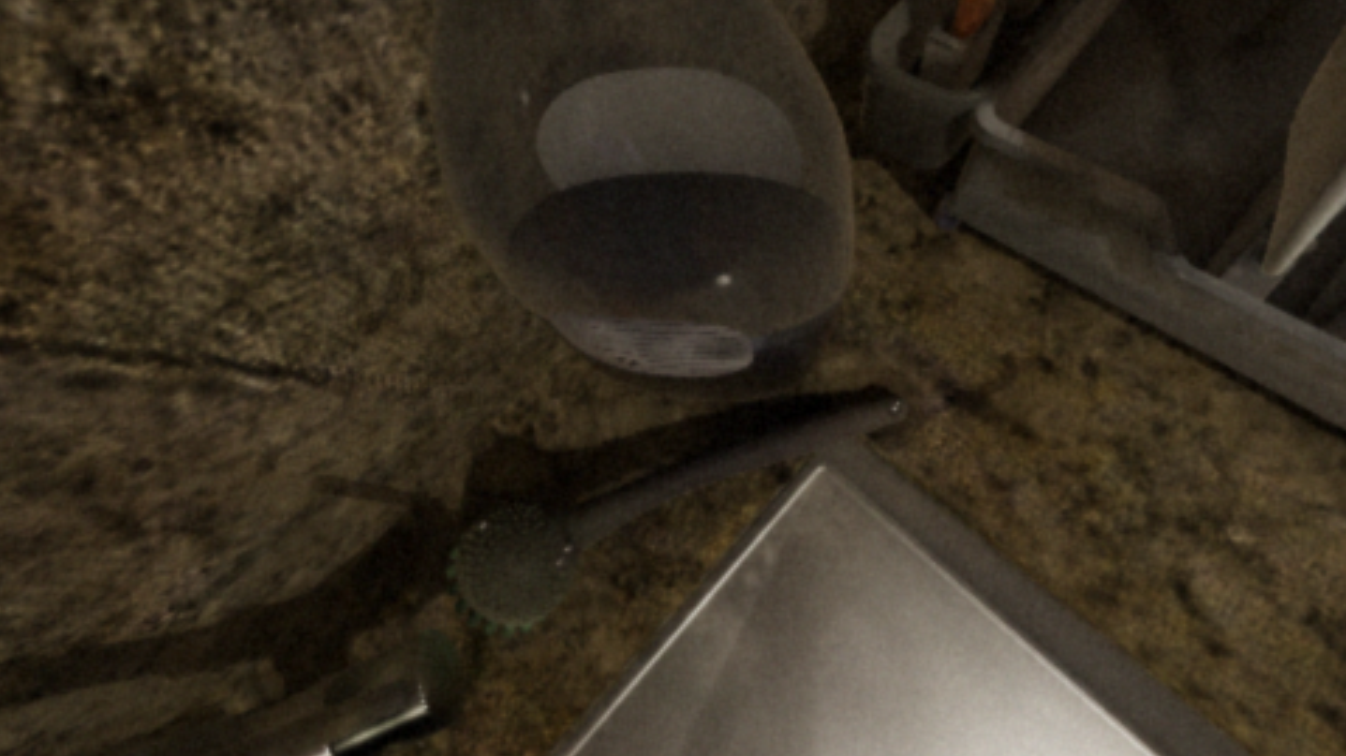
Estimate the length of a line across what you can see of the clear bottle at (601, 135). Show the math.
Real size ≈ 8.2 cm
Edge pixels: (452, 210), (794, 39)
Size in the image = √((794 − 452)² + (210 − 39)²) = 382 px
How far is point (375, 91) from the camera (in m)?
0.15
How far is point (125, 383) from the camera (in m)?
0.15
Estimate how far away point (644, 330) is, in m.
0.18
